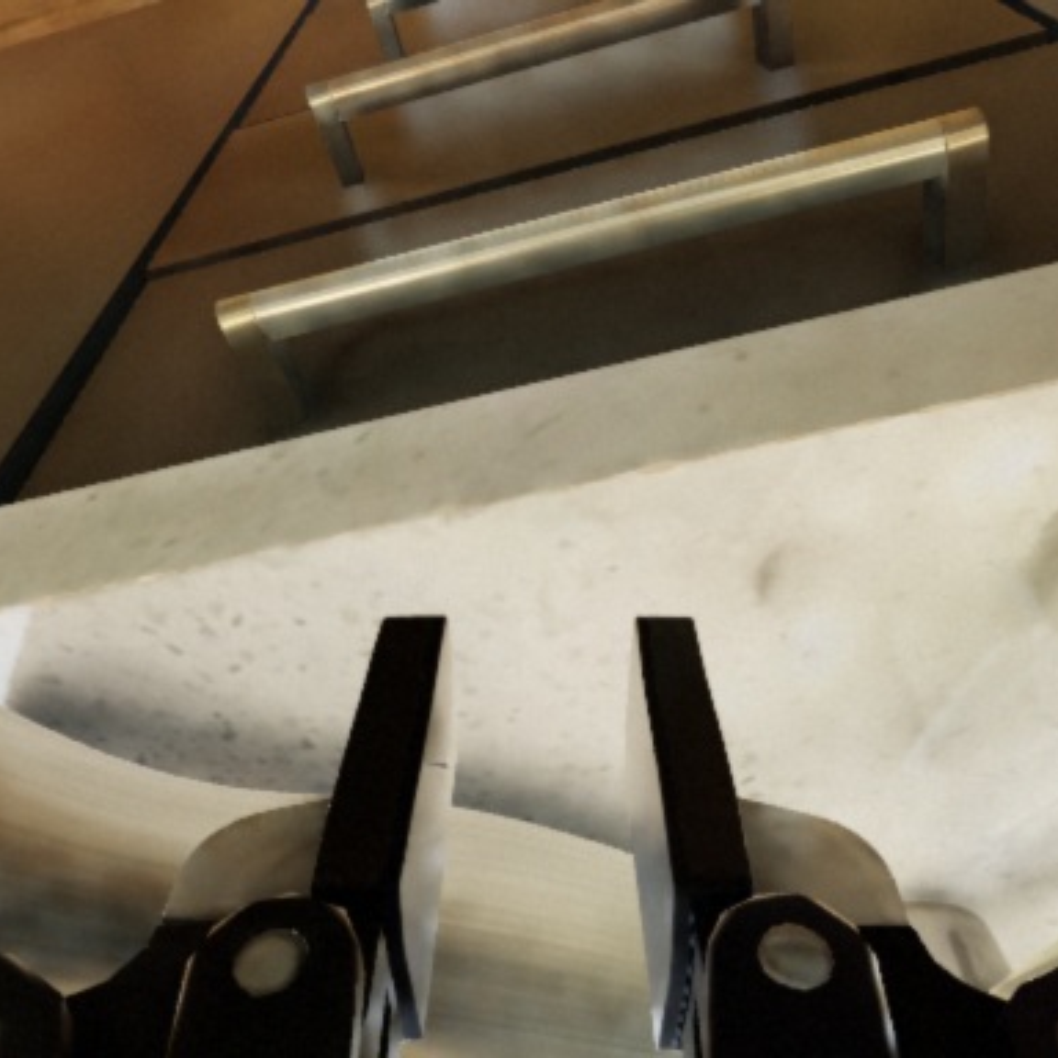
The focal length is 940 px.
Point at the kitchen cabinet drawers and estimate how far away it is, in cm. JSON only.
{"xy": [604, 64], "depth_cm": 38.5}
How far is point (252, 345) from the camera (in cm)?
21.8
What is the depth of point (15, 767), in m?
0.157
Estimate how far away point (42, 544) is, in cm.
18.5
